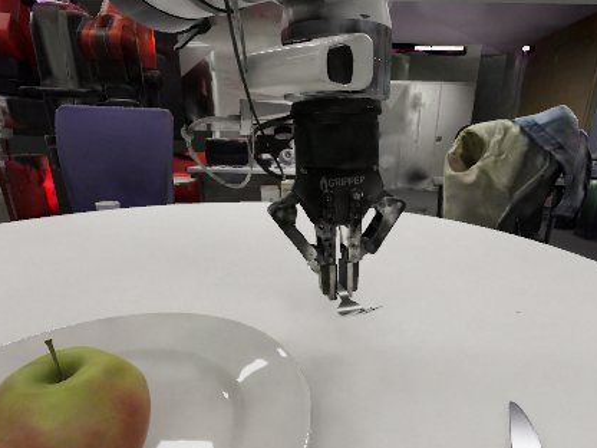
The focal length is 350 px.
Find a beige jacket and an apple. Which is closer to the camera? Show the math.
Beige jacket: at (495, 181), depth ~ 140.2 cm
Apple: at (50, 420), depth ~ 14.2 cm
Depths: 14.2 < 140.2
Answer: apple
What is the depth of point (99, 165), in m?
1.53
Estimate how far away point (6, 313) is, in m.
0.37
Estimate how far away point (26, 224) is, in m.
0.73
